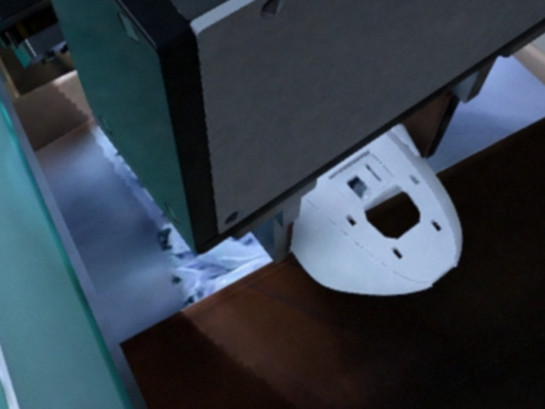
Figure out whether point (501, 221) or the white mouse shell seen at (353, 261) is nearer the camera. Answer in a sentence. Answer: Of the white mouse shell seen at (353, 261) and point (501, 221), the shallower in depth is the white mouse shell seen at (353, 261).
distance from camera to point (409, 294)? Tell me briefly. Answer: Point (409, 294) lies at roughly 29.5 inches from the camera.
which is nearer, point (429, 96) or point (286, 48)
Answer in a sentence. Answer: From the camera's viewpoint, the closer of point (429, 96) and point (286, 48) is point (286, 48).
